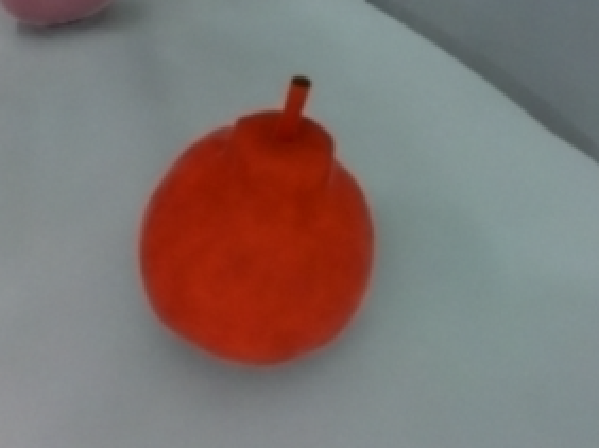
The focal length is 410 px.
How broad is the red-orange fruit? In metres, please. About 0.072 m across.
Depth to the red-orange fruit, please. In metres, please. I'd say 0.103 m.
